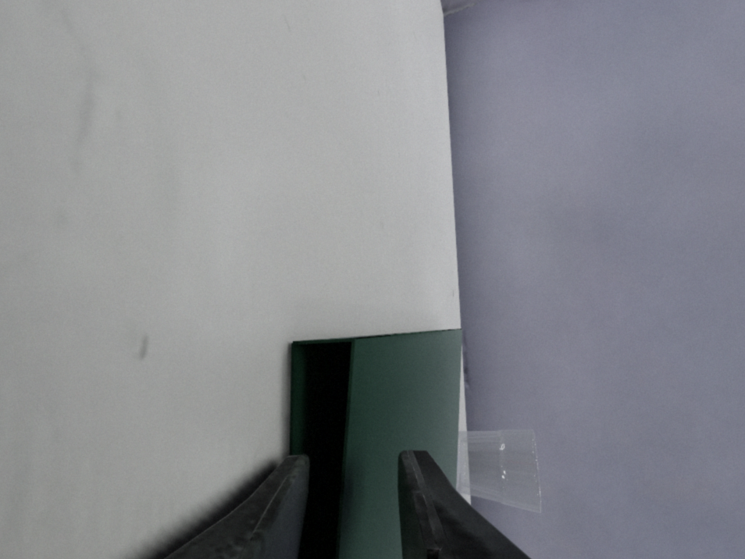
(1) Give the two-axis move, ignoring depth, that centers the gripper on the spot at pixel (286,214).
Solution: Left 2.5 cm, then up 9.1 cm
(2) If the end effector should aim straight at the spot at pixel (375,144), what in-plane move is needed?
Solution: Right 0.7 cm, then up 16.0 cm
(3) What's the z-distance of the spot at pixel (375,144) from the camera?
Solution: 22.6 cm
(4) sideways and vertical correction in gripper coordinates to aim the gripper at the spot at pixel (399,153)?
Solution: Right 2.7 cm, then up 17.8 cm
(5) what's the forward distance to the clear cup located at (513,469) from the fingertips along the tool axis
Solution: 28.8 cm
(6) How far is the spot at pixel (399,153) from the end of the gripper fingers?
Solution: 24.1 cm
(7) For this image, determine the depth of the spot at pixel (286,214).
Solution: 12.5 cm
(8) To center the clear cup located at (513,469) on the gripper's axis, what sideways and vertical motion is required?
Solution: Right 15.6 cm, then down 11.9 cm
